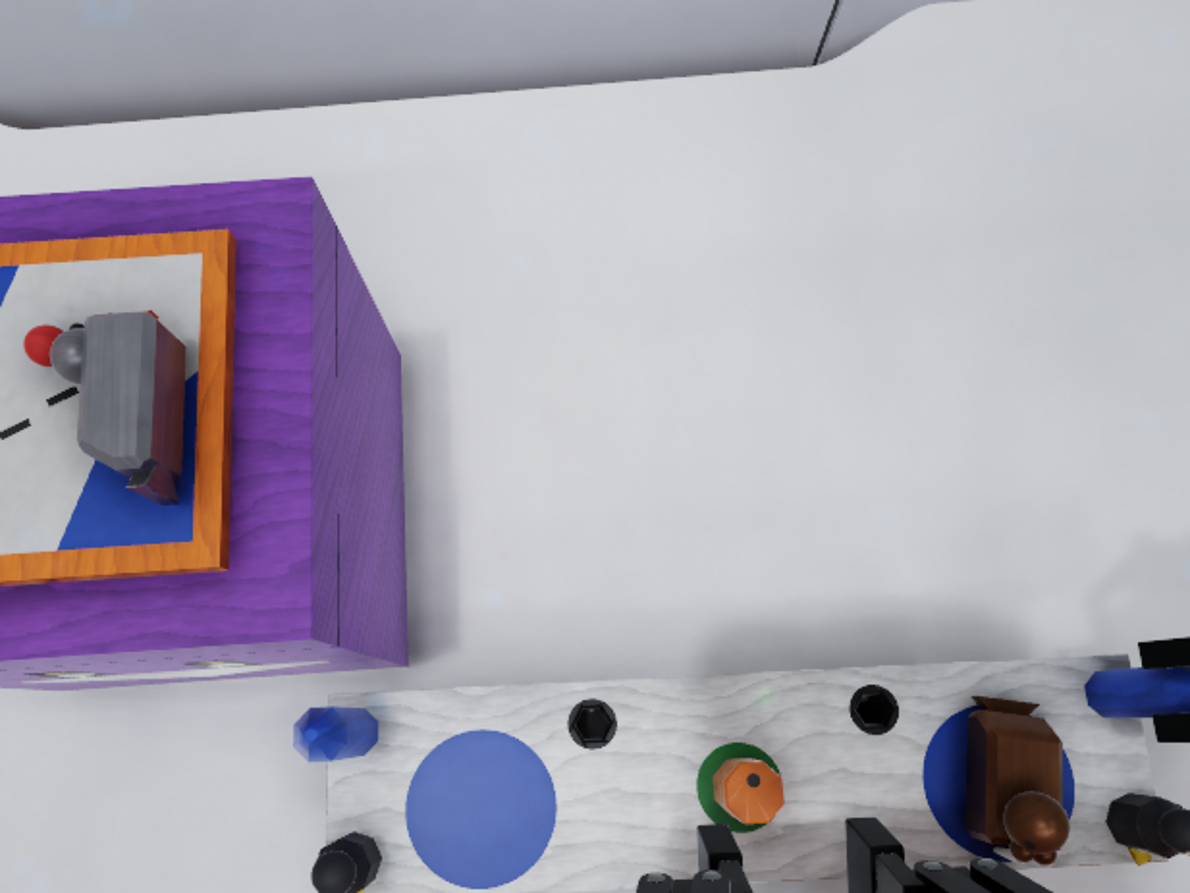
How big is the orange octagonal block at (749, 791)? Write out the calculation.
Actual size ≈ 1.6 cm
Endpoints: (749, 757), (749, 823)
Apparent size = 823 - 757 = 66 px
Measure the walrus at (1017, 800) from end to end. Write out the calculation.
Actual size ≈ 4.4 cm
Endpoints: (1016, 861), (1020, 702)
Apparent size = √((1020 - 1016)² + (861 - 702)²) = 159 px
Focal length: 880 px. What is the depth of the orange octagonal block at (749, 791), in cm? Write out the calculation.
Depth = focal length × actual size / apparent size = 880 × 1.6 / 66 = 21.3 cm
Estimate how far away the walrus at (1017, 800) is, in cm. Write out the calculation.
Depth = focal length × actual size / apparent size = 880 × 4.4 / 159 = 24.4 cm
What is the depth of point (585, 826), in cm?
24.4
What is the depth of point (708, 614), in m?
0.30
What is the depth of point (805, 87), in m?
0.35
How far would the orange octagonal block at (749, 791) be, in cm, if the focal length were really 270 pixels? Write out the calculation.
Depth = focal length × actual size / apparent size = 270 × 1.6 / 66 = 6.5 cm
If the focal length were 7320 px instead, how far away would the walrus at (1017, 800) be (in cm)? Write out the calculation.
Depth = focal length × actual size / apparent size = 7320 × 4.4 / 159 = 202.6 cm
